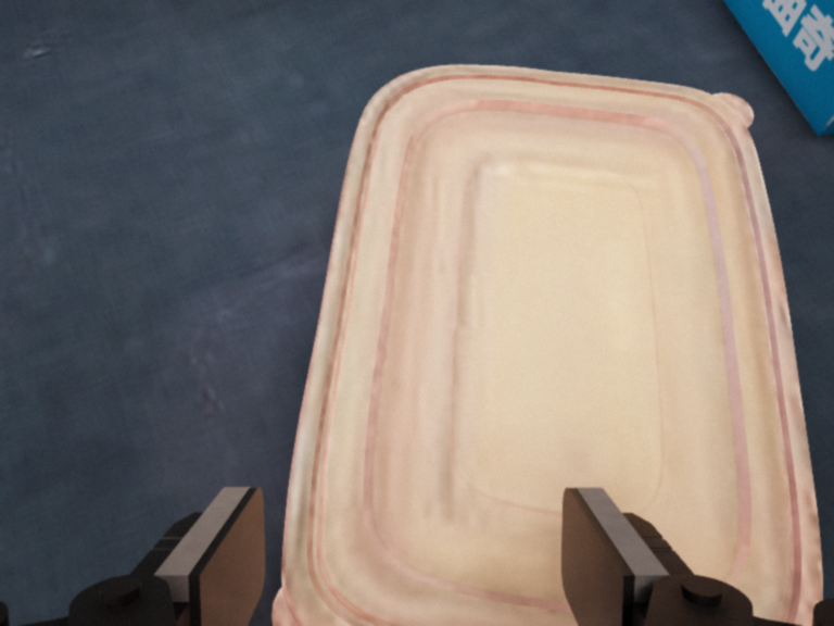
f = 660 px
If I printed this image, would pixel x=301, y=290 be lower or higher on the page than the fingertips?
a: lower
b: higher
b
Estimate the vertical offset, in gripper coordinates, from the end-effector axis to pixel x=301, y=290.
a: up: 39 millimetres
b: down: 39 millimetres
a
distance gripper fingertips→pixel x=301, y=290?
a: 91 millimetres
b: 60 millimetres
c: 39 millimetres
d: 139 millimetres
d
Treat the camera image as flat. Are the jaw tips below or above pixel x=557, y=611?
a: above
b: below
a
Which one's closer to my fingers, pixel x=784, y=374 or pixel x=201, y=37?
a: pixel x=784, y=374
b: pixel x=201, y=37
a
